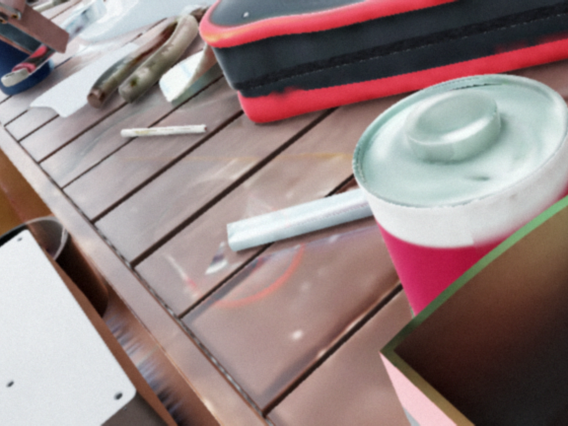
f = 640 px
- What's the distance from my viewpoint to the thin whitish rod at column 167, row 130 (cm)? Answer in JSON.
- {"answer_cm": 47.4}
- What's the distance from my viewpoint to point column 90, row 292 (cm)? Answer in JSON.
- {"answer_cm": 153.2}
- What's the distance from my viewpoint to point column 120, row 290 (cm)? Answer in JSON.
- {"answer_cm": 35.6}
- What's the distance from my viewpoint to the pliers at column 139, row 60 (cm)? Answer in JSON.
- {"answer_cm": 59.5}
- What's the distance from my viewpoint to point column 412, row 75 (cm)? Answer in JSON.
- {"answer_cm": 38.4}
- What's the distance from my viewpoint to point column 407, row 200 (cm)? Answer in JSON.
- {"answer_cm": 19.8}
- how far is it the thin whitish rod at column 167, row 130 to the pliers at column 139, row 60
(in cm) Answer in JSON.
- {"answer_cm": 15.3}
